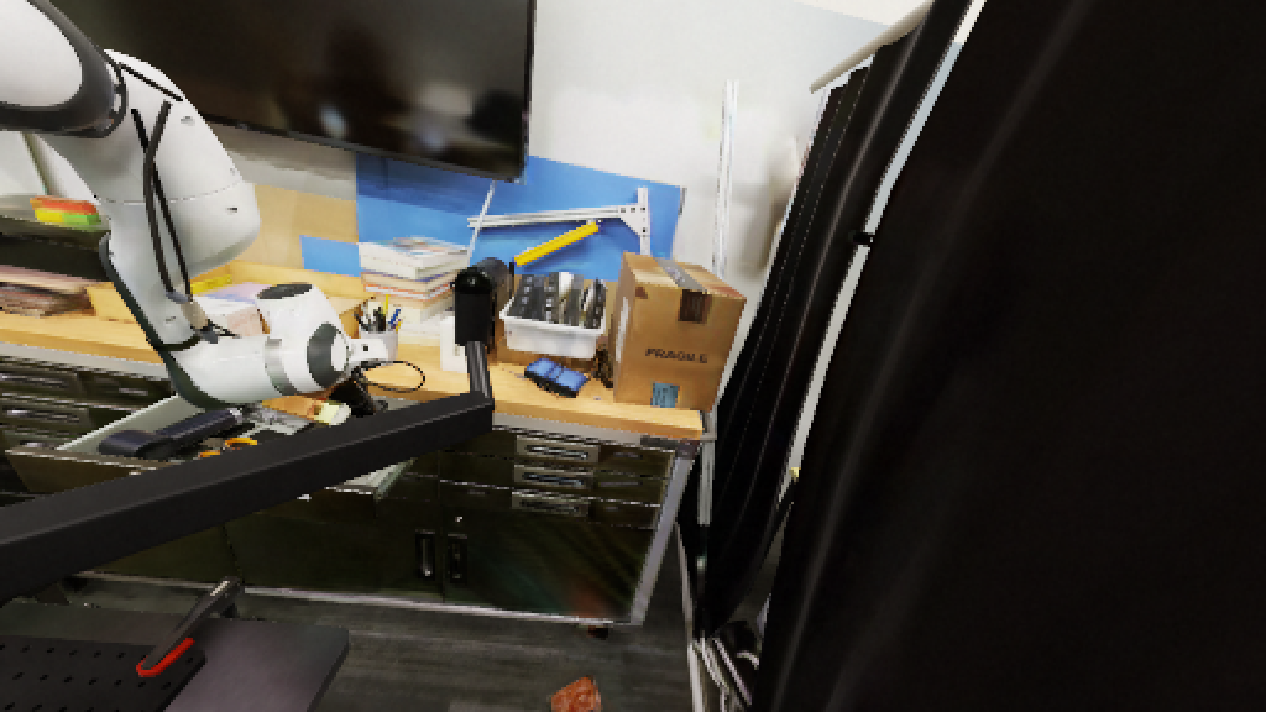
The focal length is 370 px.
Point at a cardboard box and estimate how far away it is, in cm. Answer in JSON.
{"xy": [676, 369], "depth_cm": 89.7}
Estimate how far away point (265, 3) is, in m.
1.07
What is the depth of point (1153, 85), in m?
0.36
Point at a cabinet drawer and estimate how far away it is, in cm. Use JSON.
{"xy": [614, 483], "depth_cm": 94.8}
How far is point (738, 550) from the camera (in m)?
1.29
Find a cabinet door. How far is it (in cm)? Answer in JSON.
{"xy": [522, 579], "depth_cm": 110.1}
